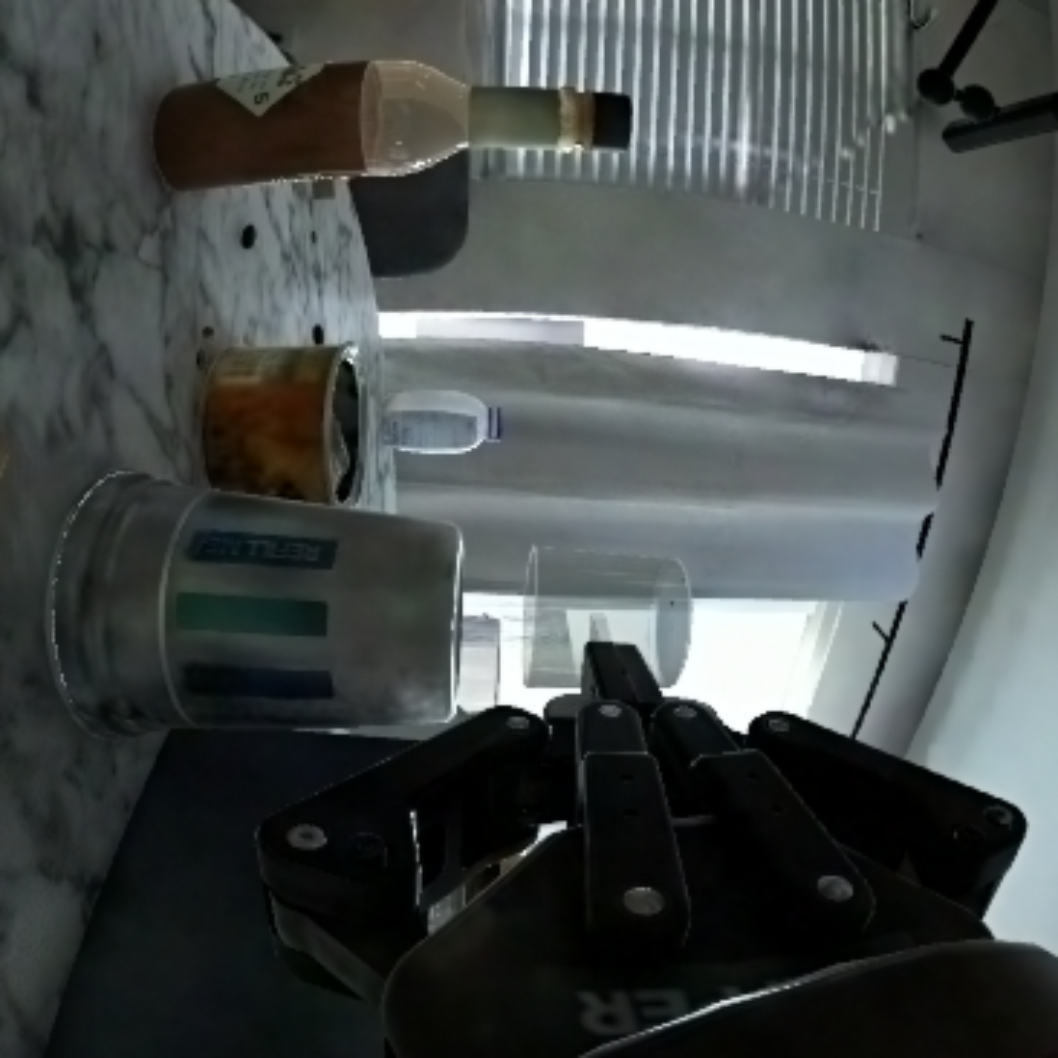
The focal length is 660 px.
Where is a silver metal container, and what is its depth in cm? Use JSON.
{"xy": [255, 591], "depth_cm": 17.6}
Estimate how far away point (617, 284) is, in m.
1.576
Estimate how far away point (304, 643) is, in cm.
17.6
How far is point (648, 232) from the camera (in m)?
1.513
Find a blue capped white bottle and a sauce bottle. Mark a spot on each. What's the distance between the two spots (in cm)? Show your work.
Blue capped white bottle: at (469, 423), depth ≈ 72.9 cm
Sauce bottle: at (281, 125), depth ≈ 18.9 cm
Difference across the image ≈ 4.9 cm
Depth difference = 72.9 - 18.9 = 54.0 cm
Distance = √(difference across the image² + depth difference²) = √(4.9² + 54.0²) = 54.2 cm
